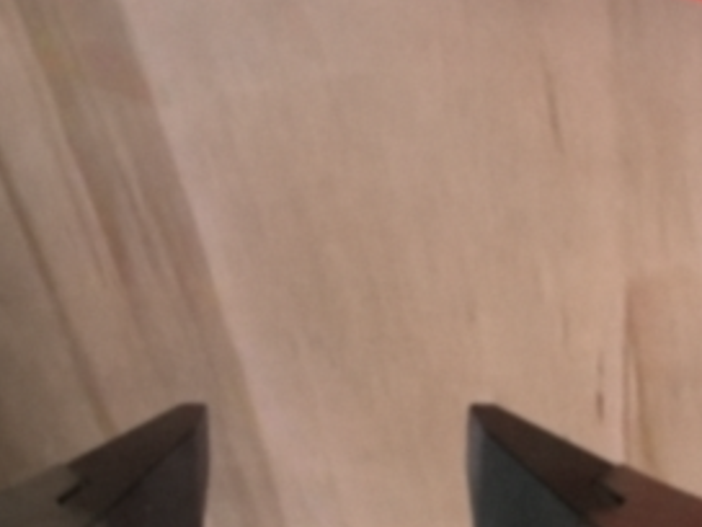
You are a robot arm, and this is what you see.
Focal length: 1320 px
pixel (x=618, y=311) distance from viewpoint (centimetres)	33.8
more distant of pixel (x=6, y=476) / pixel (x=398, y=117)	pixel (x=6, y=476)
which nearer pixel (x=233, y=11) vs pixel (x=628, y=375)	pixel (x=233, y=11)
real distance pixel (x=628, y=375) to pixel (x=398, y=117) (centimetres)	9.7
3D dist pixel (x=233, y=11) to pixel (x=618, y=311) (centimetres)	12.3
